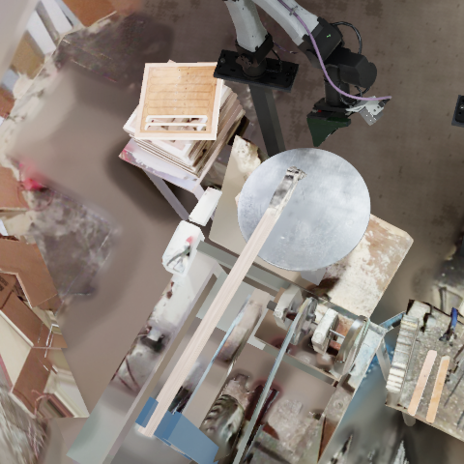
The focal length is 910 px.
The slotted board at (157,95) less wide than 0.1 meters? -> No.
